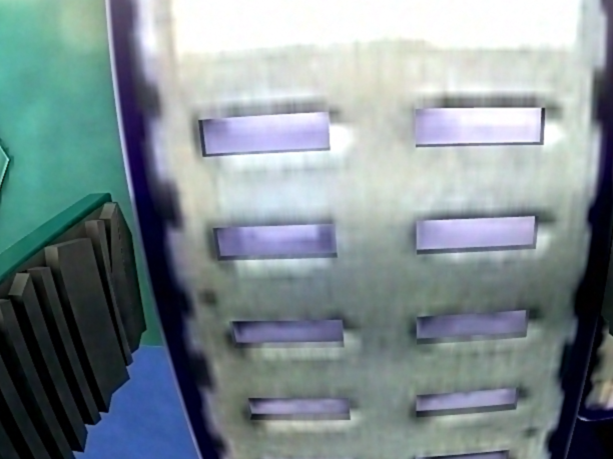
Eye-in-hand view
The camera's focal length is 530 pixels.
The straight-line distance between the grey rectangular panel at [437, 49] and point [522, 420] is 7 cm.
The estimated distance from point [197, 287] to point [43, 87] is 7 cm.
The range from the camera to the grey rectangular panel at [437, 49] is 7 cm.
From where the picture was taken, point [93, 328] is about 7 cm away.
